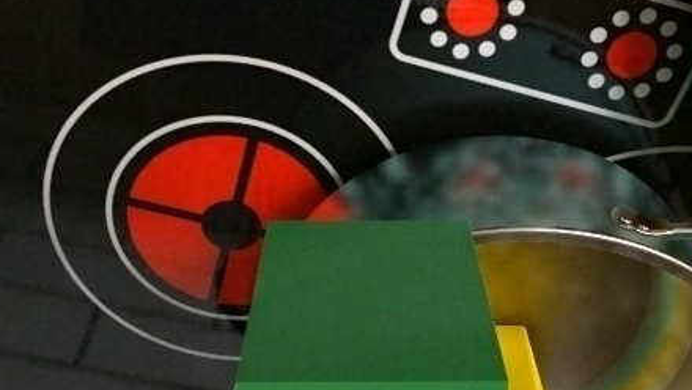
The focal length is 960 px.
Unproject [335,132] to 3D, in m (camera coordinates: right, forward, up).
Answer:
(-0.002, 0.224, 0.014)

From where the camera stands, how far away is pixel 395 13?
20.8 cm

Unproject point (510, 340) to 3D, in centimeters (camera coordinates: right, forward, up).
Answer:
(4.3, 24.6, -3.8)

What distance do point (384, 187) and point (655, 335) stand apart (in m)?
0.096

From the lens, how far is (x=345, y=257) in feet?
0.378

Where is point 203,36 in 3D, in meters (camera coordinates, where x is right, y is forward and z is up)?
(-0.031, 0.212, 0.034)

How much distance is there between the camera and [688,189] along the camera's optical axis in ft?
0.756

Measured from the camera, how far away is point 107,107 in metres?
0.222

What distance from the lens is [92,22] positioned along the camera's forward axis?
21.1 centimetres

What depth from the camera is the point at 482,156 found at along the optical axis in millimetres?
206

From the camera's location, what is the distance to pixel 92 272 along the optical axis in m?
0.248

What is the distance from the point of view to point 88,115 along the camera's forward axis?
0.732 ft

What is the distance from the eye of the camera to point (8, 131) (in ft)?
0.741
